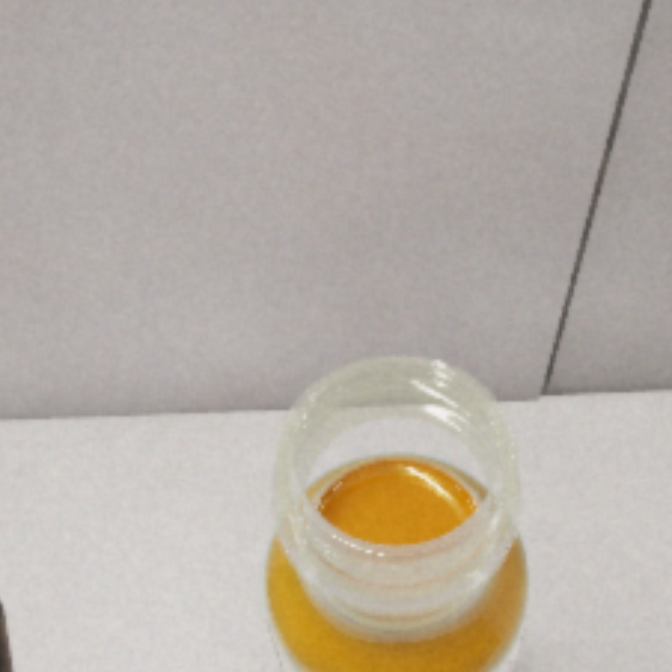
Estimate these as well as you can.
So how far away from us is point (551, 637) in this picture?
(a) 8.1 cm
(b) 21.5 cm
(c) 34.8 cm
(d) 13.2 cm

(c) 34.8 cm

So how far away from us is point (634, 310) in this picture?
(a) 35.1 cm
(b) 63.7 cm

(a) 35.1 cm

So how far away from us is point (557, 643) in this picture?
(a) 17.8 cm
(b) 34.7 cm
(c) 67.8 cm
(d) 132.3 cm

(b) 34.7 cm

